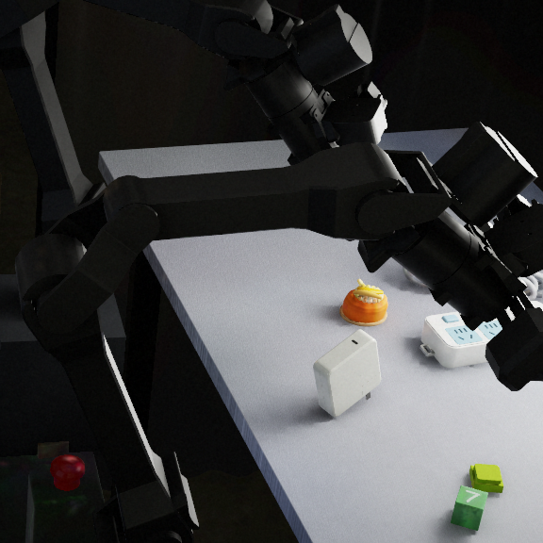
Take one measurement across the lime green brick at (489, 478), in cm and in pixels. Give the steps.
Physical size ≈ 3.3 cm
Edge pixels: (470, 478), (502, 478)
Size in pixels = 502 − 470 = 32 px
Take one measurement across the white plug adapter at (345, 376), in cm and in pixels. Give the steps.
Physical size ≈ 8.0 cm
Edge pixels: (318, 397), (377, 353)
Size in pixels = √((377 − 318)² + (397 − 353)²) = 74 px
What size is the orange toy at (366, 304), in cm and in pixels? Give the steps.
Physical size ≈ 5.1 cm
Edge pixels: (357, 325), (375, 287)
Size in pixels = √((375 − 357)² + (325 − 287)²) = 42 px
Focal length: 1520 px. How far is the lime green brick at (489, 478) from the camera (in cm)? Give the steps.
Distance from the camera = focal length × physical size ÷ size in pixels = 1520 × 3.3 ÷ 32 = 156.8 cm
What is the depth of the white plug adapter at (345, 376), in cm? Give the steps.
Distance from the camera = focal length × physical size ÷ size in pixels = 1520 × 8.0 ÷ 74 = 164.3 cm
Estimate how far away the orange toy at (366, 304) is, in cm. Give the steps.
Distance from the camera = focal length × physical size ÷ size in pixels = 1520 × 5.1 ÷ 42 = 184.6 cm
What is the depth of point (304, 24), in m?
1.547
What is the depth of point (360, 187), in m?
1.157
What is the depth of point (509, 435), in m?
1.684
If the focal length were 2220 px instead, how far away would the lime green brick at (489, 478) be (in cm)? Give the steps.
Distance from the camera = focal length × physical size ÷ size in pixels = 2220 × 3.3 ÷ 32 = 228.9 cm
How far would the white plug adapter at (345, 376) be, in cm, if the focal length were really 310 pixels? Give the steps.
Distance from the camera = focal length × physical size ÷ size in pixels = 310 × 8.0 ÷ 74 = 33.5 cm
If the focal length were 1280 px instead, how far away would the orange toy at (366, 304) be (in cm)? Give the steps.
Distance from the camera = focal length × physical size ÷ size in pixels = 1280 × 5.1 ÷ 42 = 155.4 cm
